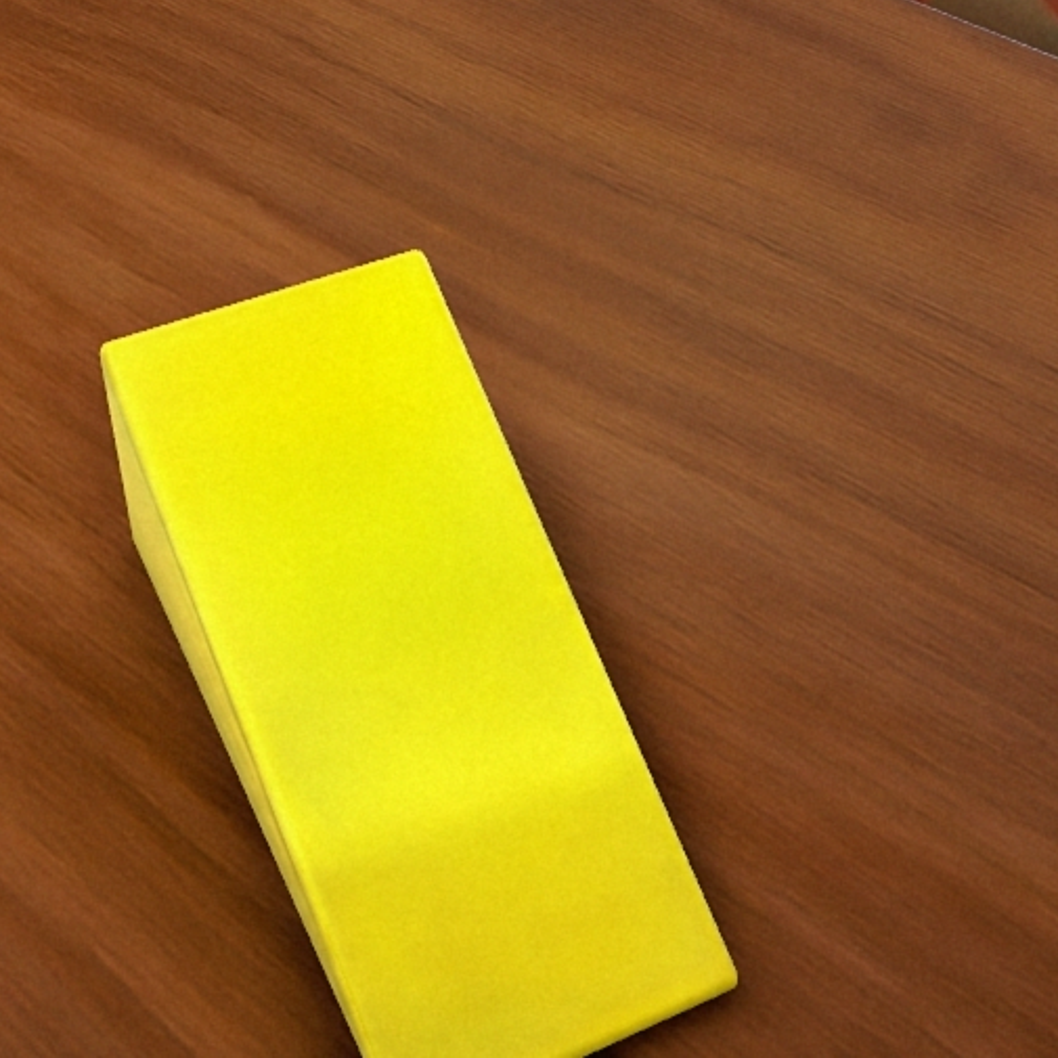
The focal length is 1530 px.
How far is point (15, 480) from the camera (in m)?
0.151
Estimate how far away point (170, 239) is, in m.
0.175
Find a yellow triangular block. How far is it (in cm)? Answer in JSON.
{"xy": [390, 751], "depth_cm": 11.7}
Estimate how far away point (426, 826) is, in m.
0.116
